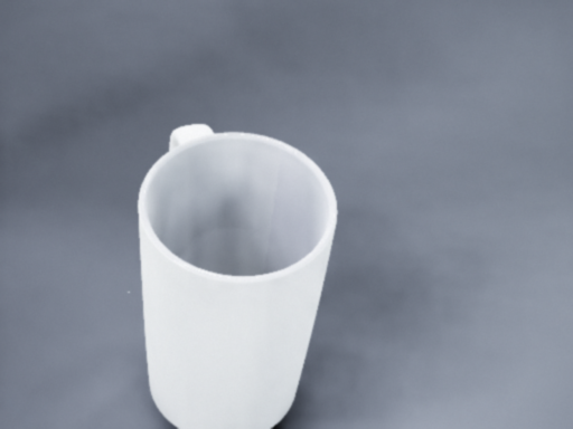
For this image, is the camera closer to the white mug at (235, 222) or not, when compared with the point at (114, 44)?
Yep
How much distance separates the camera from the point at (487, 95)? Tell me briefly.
120.8 cm, roughly.
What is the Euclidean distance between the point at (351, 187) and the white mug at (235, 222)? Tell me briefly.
~13.2 cm
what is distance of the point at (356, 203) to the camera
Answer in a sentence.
The point at (356, 203) sits about 115.1 cm away.
